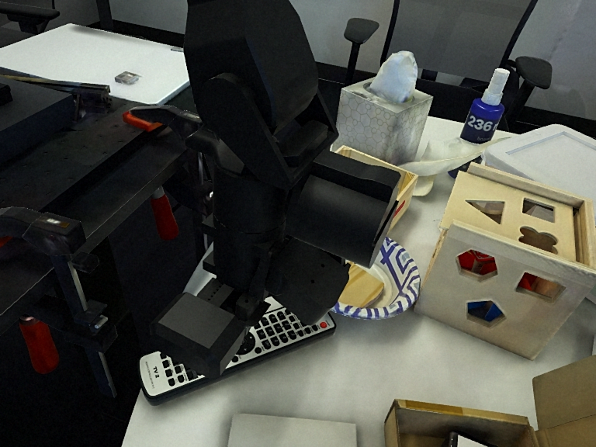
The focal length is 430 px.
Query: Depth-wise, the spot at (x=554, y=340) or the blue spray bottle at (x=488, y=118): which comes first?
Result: the spot at (x=554, y=340)
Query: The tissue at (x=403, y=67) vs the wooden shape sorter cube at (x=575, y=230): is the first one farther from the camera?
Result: yes
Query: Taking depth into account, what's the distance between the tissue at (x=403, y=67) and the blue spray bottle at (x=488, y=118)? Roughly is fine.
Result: 7 in
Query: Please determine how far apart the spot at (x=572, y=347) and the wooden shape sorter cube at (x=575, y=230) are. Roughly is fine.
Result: 6 in
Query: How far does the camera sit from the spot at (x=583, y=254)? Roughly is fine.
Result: 17 in
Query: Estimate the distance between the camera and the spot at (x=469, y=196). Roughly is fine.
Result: 19 in
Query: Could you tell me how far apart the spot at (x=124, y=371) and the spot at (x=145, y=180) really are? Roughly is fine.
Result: 15 in
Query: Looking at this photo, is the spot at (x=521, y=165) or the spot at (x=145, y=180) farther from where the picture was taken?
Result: the spot at (x=521, y=165)
